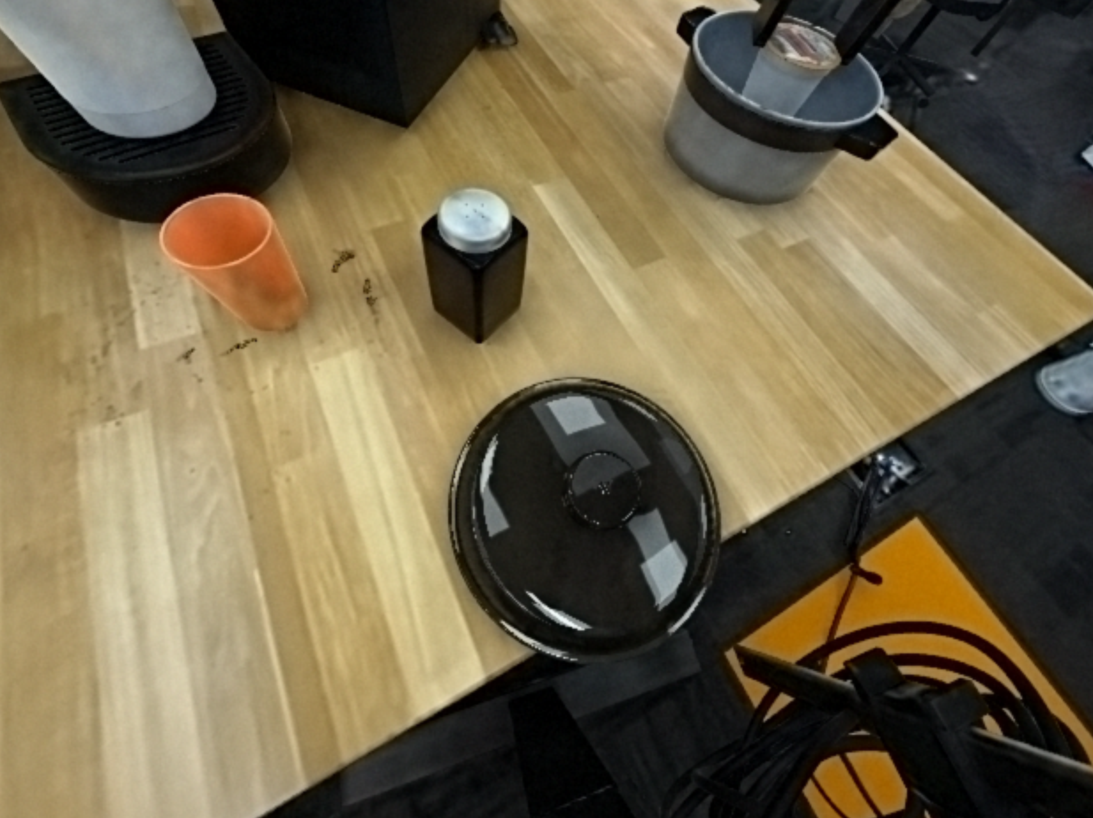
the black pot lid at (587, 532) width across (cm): 12
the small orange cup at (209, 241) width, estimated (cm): 4
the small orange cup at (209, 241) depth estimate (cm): 19
